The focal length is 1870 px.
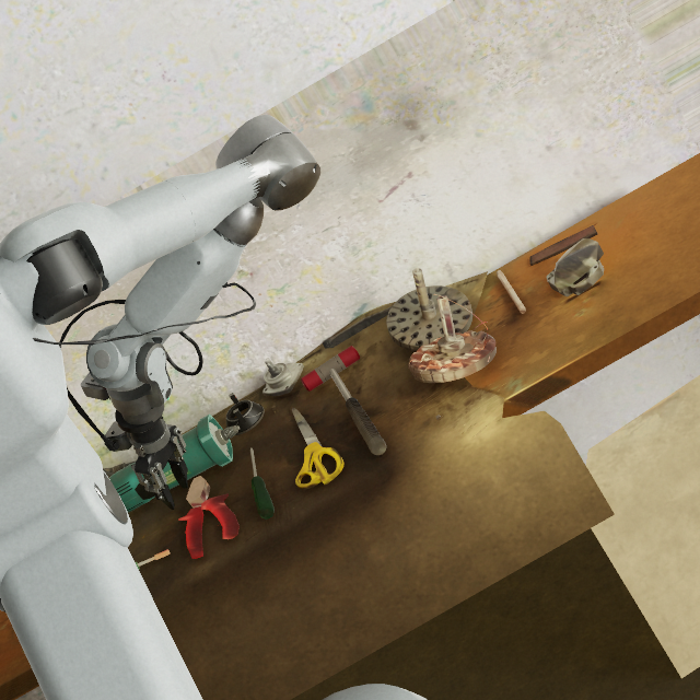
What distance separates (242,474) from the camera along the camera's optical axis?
9.556ft

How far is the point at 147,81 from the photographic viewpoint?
2802 millimetres

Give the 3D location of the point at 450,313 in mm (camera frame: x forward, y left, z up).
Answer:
(2783, -149, 55)

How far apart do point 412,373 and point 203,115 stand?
1.659ft

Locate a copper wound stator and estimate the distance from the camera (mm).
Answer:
(434, 368), 2762 mm

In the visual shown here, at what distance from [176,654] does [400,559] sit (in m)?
0.417

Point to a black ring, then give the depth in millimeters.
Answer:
[257, 411], 3007 millimeters

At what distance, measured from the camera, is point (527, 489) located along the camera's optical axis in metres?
2.645

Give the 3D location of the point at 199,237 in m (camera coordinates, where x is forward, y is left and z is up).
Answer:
(2.412, 0.194, 0.145)

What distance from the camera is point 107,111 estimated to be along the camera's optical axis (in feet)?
9.232

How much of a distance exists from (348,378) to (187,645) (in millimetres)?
526

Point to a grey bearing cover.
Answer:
[284, 377]

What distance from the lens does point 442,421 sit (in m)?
2.753

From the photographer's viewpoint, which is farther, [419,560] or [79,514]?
[419,560]

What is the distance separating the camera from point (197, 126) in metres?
2.850

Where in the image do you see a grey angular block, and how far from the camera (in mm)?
(583, 275), 2838 mm

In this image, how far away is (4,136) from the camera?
280.6 cm

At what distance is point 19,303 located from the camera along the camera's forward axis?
2.286 meters

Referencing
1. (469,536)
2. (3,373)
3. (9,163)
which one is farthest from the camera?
(9,163)

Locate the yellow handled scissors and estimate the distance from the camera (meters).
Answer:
(310, 435), 2.890 meters

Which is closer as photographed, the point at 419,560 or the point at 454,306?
the point at 419,560

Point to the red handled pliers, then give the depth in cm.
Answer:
(214,503), 287.1 cm

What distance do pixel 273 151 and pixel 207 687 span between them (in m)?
0.795
